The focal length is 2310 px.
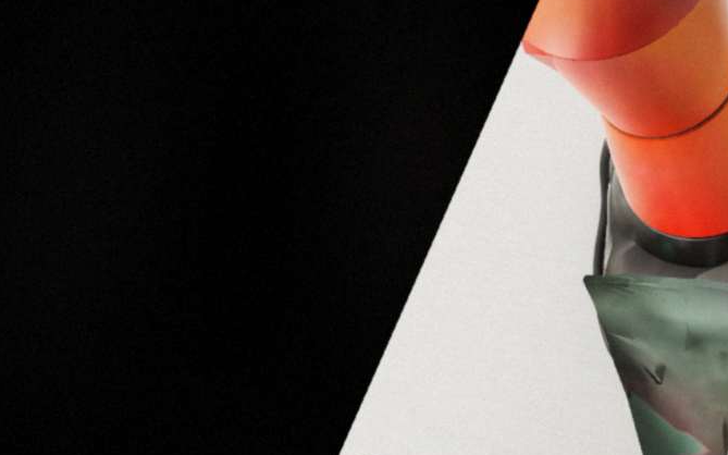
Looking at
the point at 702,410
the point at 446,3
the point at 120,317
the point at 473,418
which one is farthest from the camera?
the point at 473,418

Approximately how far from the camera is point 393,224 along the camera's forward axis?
66.7cm

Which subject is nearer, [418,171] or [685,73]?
[418,171]

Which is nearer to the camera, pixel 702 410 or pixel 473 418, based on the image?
pixel 702 410

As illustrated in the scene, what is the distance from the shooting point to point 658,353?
1.06m

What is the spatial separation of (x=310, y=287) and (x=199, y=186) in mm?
63

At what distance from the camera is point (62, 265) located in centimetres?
54.6

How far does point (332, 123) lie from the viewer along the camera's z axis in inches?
24.92

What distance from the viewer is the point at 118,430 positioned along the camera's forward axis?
0.57m

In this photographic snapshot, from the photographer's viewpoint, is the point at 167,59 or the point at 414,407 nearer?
the point at 167,59

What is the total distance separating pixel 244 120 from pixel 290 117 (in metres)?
0.02

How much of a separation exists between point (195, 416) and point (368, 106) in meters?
0.11

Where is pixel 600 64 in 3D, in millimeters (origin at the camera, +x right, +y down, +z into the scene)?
(109, -75, 1067)

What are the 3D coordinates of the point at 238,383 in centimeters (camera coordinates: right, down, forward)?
(-3.3, 4.1, 61.4)

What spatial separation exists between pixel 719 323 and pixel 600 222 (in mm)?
251

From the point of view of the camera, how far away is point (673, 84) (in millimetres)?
1091

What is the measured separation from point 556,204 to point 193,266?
72.9 centimetres

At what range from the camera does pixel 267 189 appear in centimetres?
61.2

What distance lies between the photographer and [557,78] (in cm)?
134.8

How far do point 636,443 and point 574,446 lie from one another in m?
0.03

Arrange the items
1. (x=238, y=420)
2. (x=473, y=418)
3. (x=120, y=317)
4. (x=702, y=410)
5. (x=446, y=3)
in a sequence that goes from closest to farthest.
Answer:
(x=120, y=317) → (x=238, y=420) → (x=446, y=3) → (x=702, y=410) → (x=473, y=418)

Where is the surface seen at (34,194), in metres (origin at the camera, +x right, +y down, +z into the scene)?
(-0.076, -0.008, 0.533)

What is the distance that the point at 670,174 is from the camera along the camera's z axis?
1.16m
